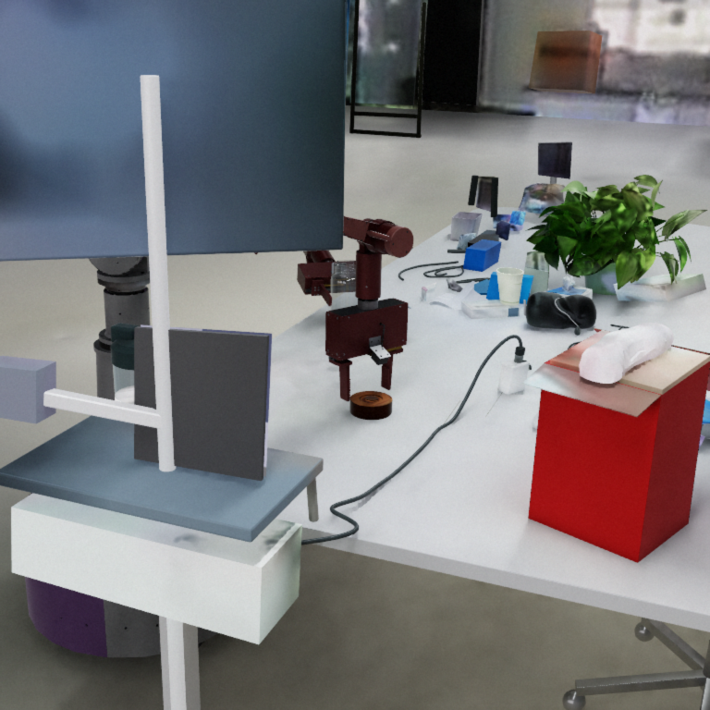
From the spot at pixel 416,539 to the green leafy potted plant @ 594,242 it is 1.32 m.
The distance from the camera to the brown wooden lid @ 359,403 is 1.85 m.
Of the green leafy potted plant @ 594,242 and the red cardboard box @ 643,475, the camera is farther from the green leafy potted plant.
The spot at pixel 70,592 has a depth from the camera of 2.25 m.
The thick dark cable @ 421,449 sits 1.72 m from the camera.
